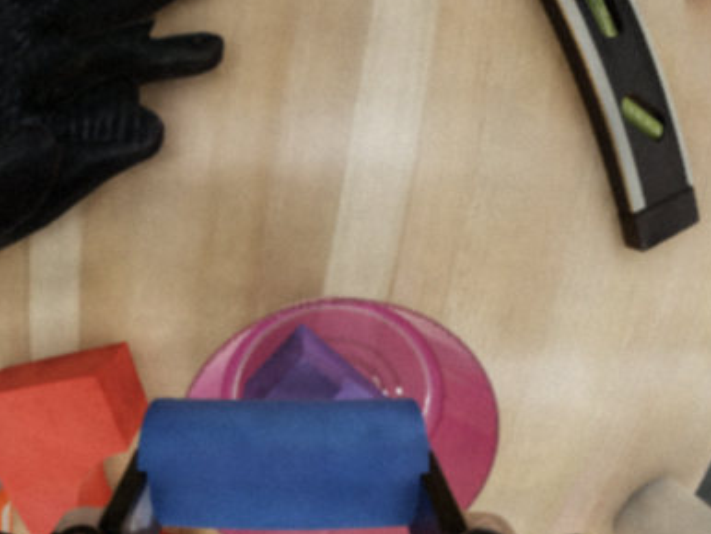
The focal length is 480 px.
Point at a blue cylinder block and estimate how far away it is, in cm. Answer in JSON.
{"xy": [244, 466], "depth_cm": 11.6}
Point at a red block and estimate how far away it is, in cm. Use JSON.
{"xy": [26, 428], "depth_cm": 17.6}
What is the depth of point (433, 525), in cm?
10.1
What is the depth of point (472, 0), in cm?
15.5
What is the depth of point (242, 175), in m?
0.18
